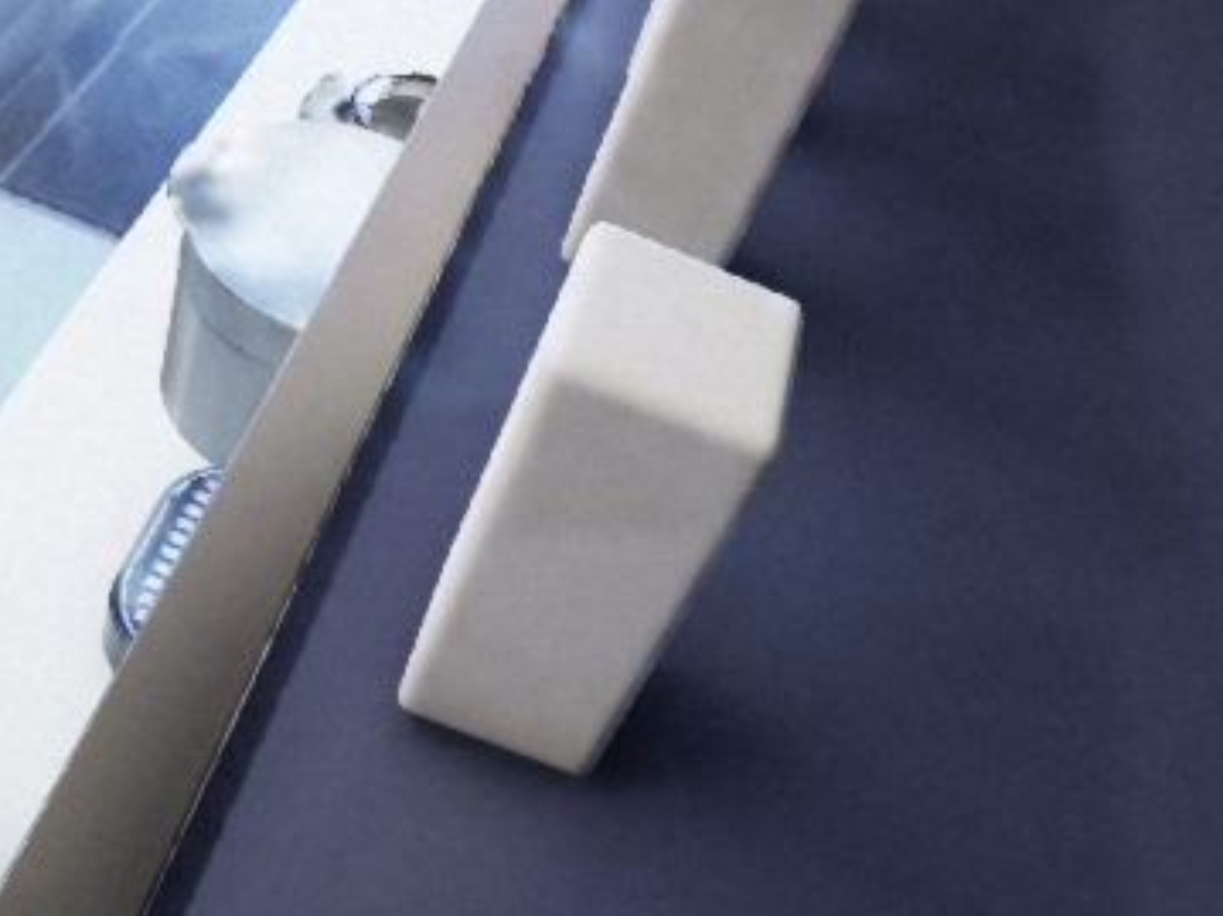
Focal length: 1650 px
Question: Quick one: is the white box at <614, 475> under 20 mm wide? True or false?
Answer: false

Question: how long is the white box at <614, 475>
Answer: 83 mm

